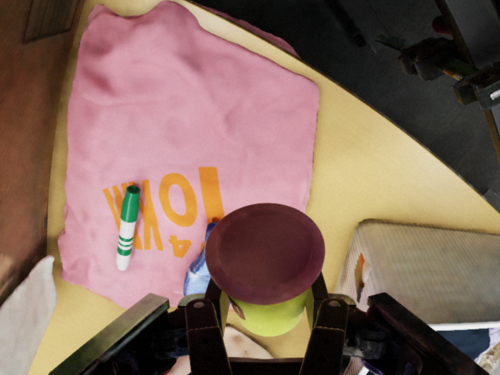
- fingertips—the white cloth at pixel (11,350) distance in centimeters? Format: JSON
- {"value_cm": 31.7}
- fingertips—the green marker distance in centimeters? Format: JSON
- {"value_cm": 22.8}
